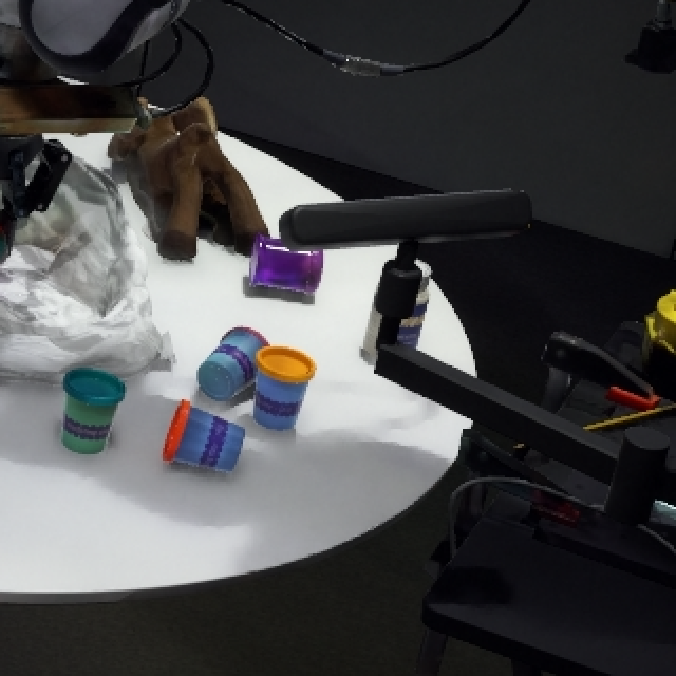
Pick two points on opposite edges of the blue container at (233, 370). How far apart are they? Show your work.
True size ≈ 6.6 cm
Opposite edges: (207, 395), (259, 338)
Size in the image = √((259 - 207)² + (395 - 338)²) = 77 px
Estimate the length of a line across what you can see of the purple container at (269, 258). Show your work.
True size ≈ 5.3 cm
Opposite edges: (251, 258), (310, 268)
Size in the image = √((310 - 251)² + (268 - 258)²) = 60 px
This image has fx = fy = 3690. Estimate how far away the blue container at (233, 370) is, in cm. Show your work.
Distance from the camera = focal length · true size / size in the image = 3690 · 6.6 / 77 = 316.3 cm
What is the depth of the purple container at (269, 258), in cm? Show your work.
Distance from the camera = focal length · true size / size in the image = 3690 · 5.3 / 60 = 325.9 cm
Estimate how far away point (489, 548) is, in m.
2.878
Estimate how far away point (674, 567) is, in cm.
287.7
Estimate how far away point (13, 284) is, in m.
3.190
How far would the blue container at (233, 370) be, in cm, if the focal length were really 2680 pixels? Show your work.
Distance from the camera = focal length · true size / size in the image = 2680 · 6.6 / 77 = 229.7 cm
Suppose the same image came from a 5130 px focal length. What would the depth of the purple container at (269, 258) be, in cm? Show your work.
Distance from the camera = focal length · true size / size in the image = 5130 · 5.3 / 60 = 453.1 cm
